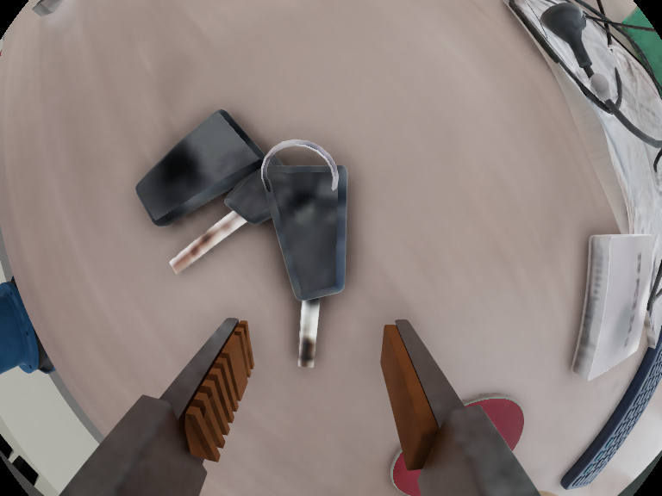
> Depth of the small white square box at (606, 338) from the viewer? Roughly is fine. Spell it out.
ten centimetres
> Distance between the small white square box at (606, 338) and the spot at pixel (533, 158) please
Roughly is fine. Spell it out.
twelve centimetres
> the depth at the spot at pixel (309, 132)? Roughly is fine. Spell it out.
eleven centimetres
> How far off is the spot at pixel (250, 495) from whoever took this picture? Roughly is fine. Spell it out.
twelve centimetres
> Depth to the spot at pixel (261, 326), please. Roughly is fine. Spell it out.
eleven centimetres
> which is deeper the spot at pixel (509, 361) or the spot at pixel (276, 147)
the spot at pixel (509, 361)
